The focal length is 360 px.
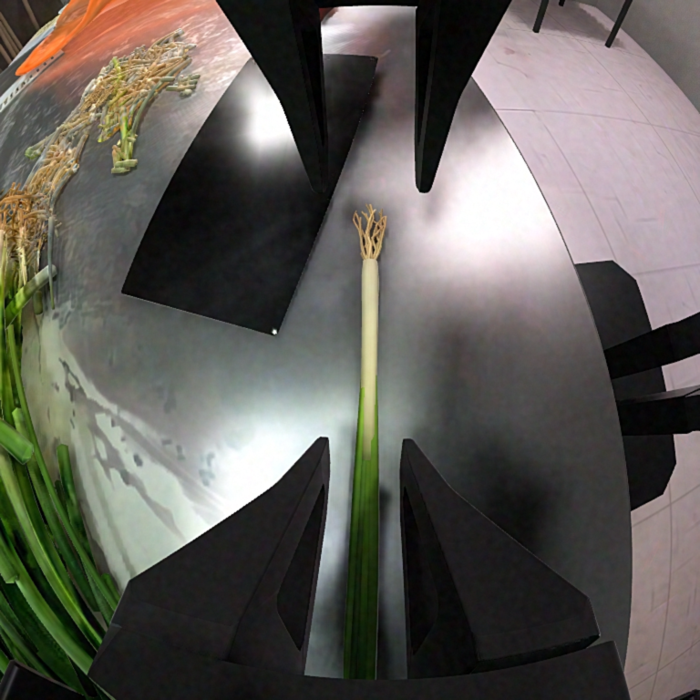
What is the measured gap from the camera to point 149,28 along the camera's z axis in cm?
22.3

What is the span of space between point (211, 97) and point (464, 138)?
0.513 feet

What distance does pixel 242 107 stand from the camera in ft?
0.526

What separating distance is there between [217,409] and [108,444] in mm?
61

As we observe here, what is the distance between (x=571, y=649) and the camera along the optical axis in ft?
0.099

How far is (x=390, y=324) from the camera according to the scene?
5.29 inches

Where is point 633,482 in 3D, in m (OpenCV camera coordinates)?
(0.651, 0.305, 0.596)

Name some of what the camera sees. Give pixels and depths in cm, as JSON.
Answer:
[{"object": "root tuft", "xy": [376, 251], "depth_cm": 13.7}, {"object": "green onion", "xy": [363, 612], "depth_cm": 10.7}]

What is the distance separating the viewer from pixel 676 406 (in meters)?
0.318

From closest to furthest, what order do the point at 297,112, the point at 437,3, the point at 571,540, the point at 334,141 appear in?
the point at 437,3, the point at 297,112, the point at 571,540, the point at 334,141

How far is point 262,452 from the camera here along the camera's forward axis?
127 mm

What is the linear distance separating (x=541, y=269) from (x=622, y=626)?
0.581 ft

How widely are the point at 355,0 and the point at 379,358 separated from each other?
14.0cm

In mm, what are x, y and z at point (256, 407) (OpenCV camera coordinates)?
(-36, 22, 131)

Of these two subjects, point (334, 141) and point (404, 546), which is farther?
point (334, 141)

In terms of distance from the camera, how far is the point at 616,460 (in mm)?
115

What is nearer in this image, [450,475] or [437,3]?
[437,3]

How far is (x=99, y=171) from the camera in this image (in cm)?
17.0
